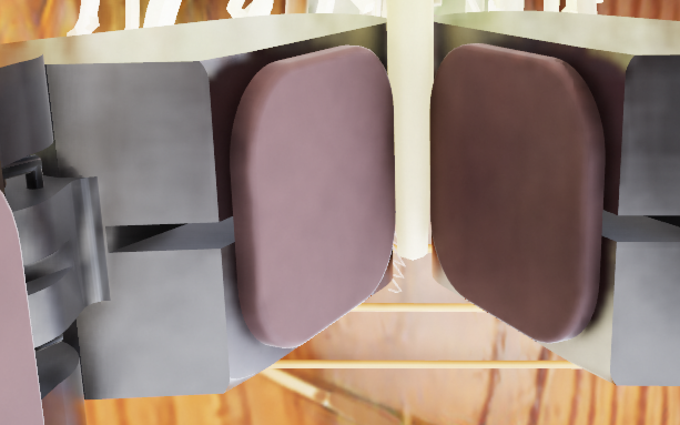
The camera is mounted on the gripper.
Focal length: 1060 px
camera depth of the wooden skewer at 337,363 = 0.28 meters
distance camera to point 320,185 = 0.11 meters
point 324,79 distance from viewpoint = 0.11 meters
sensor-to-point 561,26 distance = 0.12 meters
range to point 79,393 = 0.10 meters
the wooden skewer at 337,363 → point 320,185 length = 0.17 meters
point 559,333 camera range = 0.11 meters
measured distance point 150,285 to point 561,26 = 0.05 meters
